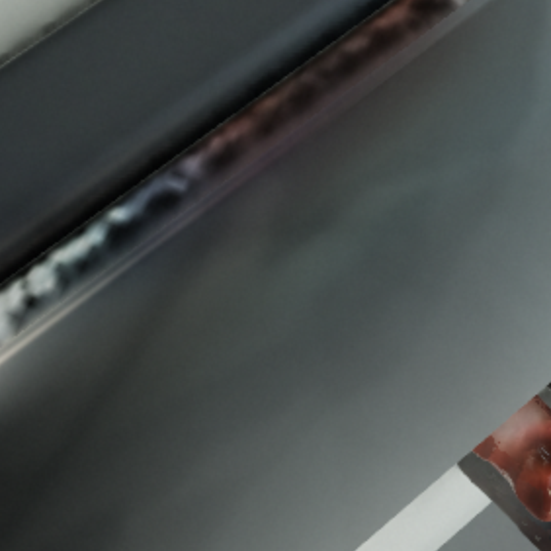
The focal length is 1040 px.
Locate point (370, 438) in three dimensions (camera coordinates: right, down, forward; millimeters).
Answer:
(21, 36, 240)

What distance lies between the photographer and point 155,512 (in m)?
0.16

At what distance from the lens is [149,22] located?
3.71 inches

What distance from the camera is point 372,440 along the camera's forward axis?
24.3cm

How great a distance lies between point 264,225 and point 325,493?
0.17 m

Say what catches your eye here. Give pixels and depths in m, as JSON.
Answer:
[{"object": "laptop", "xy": [446, 2], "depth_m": 0.093}]

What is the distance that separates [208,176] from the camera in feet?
0.29

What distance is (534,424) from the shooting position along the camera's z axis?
61.0 centimetres

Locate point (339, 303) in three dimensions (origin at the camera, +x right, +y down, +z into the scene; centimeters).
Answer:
(0.8, 0.4, 13.9)

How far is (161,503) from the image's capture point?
0.16 metres

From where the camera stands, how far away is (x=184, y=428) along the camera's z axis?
136 millimetres

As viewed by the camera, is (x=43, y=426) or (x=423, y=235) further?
(x=423, y=235)

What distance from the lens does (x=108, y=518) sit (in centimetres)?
14.4

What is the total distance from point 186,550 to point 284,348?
7.3 centimetres

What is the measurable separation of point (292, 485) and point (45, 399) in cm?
12.7
